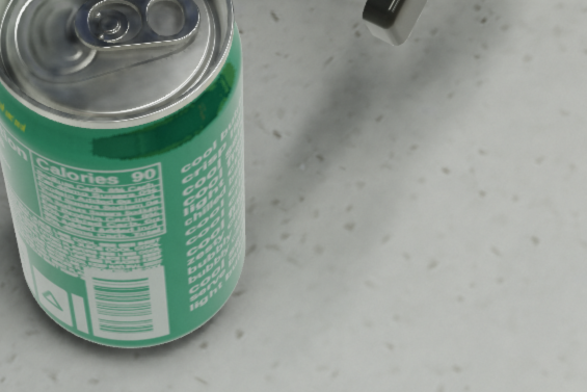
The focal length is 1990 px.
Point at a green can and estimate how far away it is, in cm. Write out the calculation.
Location: (164, 85)
Opposite edges: (3, 173), (243, 169)
Span in pixels = sqrt((243 - 3)^2 + (173 - 169)^2) = 240 px
Physical span ≈ 5.5 cm
Depth = focal length * physical span / span in pixels = 1990 * 5.5 / 240 = 45.6 cm
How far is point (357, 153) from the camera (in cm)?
53.6
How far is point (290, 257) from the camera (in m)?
0.519
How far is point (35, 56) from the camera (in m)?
0.425
